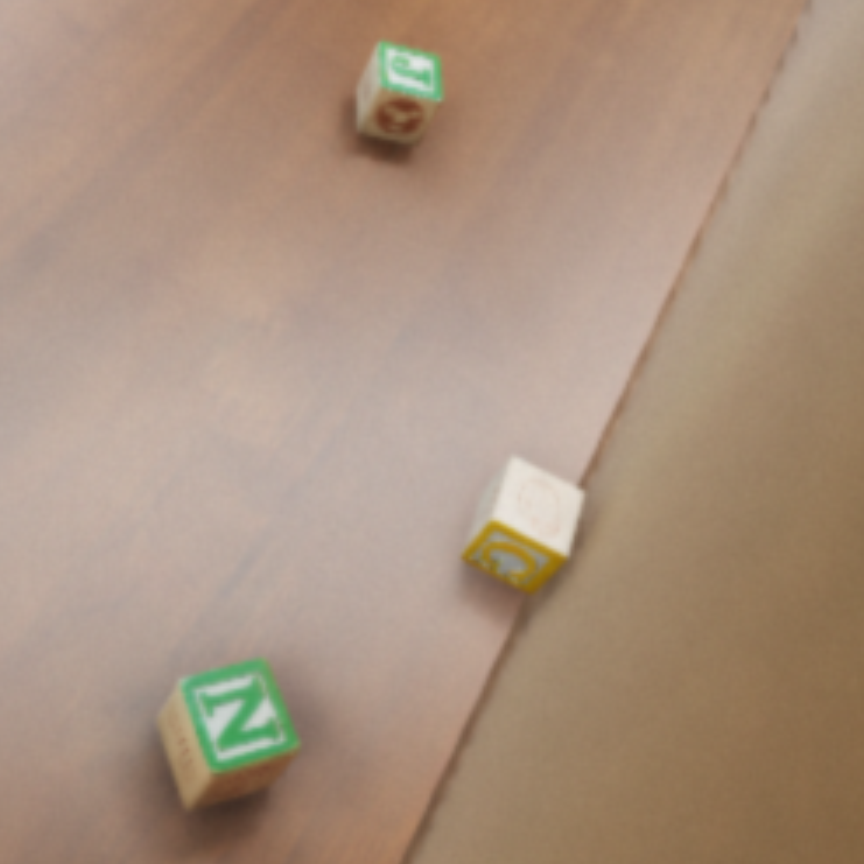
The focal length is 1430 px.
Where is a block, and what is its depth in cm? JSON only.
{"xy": [222, 746], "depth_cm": 41.5}
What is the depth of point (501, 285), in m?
0.610
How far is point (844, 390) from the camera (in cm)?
32.8
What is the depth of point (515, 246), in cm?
62.7
